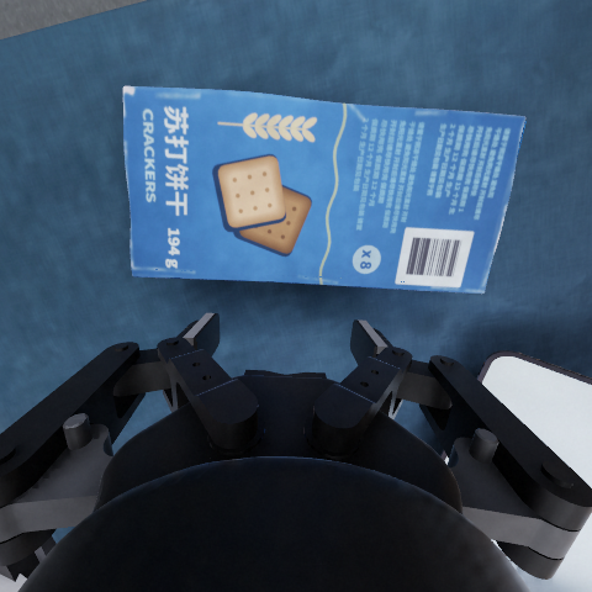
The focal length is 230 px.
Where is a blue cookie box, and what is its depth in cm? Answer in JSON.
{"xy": [394, 227], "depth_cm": 13.2}
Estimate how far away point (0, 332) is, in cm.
19.2
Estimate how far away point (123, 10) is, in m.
0.147
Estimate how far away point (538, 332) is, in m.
0.198
